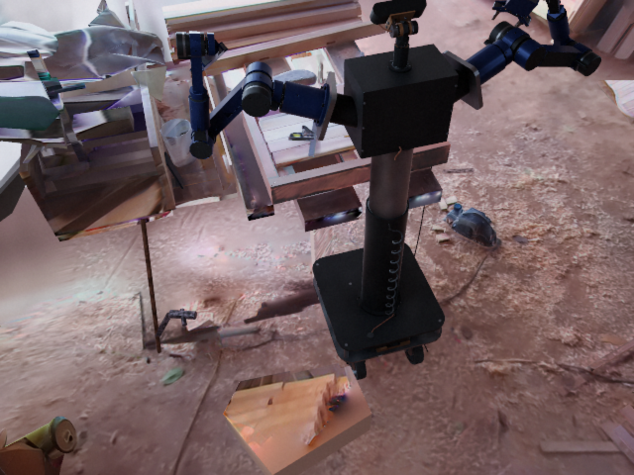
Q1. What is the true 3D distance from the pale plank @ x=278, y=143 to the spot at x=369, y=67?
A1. 0.76 m.

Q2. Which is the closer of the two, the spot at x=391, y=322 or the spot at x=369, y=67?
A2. The spot at x=369, y=67.

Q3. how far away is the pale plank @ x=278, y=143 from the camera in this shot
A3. 2.35 m.

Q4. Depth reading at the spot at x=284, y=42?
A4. 2.97 m.

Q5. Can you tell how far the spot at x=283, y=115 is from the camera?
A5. 2.49 m.

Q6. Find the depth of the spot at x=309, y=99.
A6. 1.66 m.

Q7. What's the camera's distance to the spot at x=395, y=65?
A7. 1.64 m.

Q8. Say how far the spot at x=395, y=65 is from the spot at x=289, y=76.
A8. 1.20 m.

